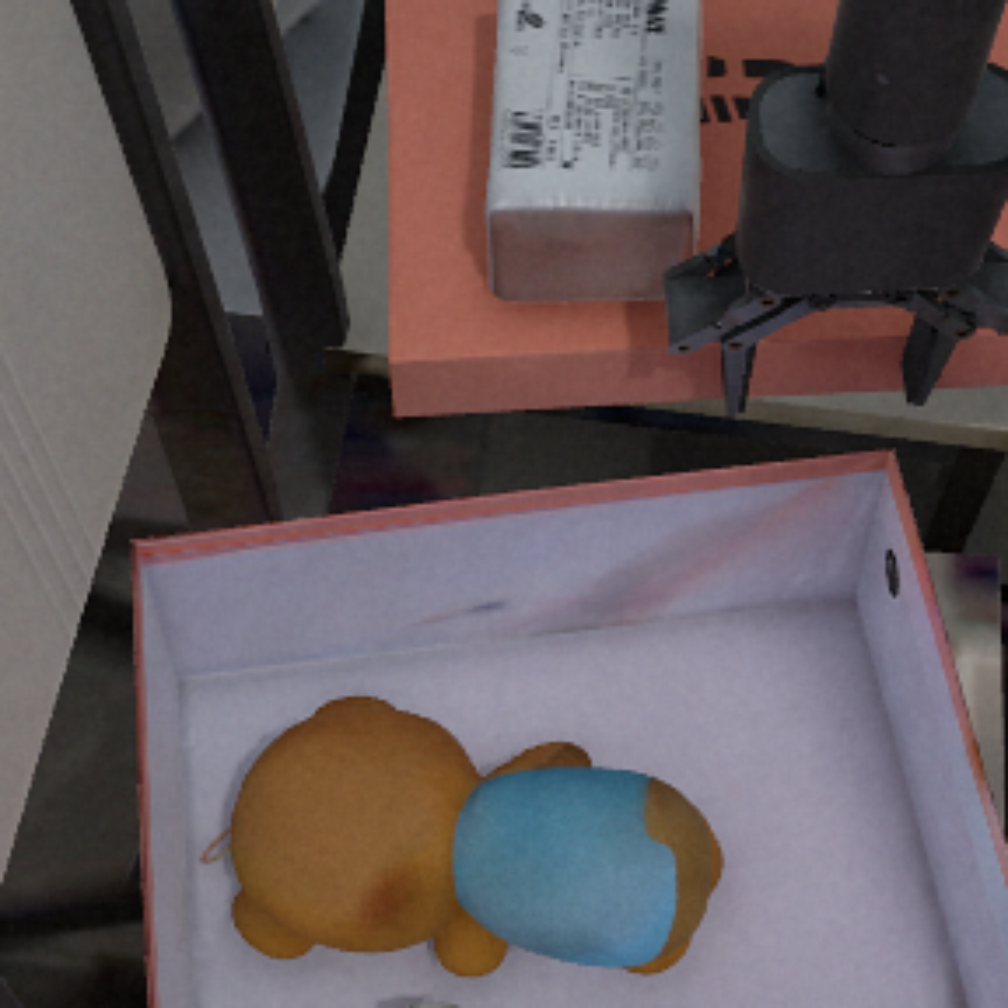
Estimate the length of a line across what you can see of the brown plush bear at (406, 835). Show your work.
Physical span ≈ 19.8 cm
Endpoints: (231, 819), (724, 865)
Apparent span = √((724 − 231)² + (865 − 819)²) = 495 px
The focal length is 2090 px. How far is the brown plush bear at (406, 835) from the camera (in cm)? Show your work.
Depth = focal length × physical span ÷ apparent span = 2090 × 19.8 ÷ 495 = 83.6 cm
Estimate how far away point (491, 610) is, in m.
0.94
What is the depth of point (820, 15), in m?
0.96
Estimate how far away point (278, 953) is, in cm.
84.4
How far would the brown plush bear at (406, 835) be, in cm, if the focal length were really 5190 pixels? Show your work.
Depth = focal length × physical span ÷ apparent span = 5190 × 19.8 ÷ 495 = 207.6 cm
